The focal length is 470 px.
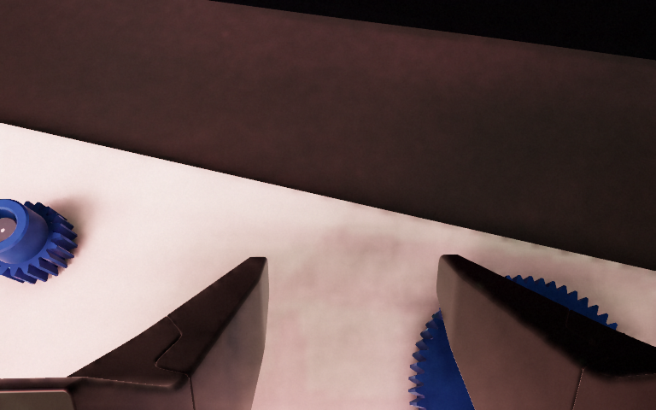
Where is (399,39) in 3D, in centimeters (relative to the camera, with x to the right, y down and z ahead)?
(2.8, -6.5, 18.5)

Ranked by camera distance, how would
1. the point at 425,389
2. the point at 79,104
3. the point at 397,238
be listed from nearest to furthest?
the point at 425,389
the point at 397,238
the point at 79,104

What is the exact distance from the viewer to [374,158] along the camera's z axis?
6.49 inches

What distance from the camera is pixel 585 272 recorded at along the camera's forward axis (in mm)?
144

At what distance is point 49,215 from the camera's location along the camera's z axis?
0.446 ft

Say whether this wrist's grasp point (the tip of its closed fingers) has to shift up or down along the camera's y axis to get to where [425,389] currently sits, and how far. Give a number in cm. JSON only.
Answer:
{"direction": "down", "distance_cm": 3.1}

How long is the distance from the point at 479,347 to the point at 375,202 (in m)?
0.08

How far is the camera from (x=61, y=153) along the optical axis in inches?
6.12

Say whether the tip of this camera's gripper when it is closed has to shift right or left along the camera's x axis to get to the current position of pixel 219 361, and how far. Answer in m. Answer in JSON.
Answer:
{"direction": "left", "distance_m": 0.022}

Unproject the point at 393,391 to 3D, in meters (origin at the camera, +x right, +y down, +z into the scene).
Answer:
(0.018, 0.052, 0.130)

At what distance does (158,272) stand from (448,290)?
0.09m

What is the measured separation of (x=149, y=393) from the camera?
47 millimetres

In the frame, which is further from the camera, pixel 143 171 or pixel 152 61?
pixel 152 61

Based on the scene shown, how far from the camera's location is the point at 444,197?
160mm

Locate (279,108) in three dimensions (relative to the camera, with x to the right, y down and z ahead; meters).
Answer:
(-0.018, -0.036, 0.172)

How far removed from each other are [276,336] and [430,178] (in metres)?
0.07

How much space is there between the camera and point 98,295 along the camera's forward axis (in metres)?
0.14

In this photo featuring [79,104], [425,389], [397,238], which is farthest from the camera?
[79,104]

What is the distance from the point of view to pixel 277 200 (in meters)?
0.15

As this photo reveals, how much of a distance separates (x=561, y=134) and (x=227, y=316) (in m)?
0.15

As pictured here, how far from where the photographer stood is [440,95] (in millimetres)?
176

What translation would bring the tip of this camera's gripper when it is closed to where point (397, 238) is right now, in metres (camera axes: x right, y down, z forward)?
(0.016, -0.007, 0.035)

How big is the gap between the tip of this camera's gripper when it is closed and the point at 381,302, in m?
0.03

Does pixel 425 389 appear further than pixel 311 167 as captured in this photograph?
No

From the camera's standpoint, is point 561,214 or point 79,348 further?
point 561,214

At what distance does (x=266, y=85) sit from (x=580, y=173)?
117 millimetres

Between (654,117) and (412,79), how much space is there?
0.298 feet
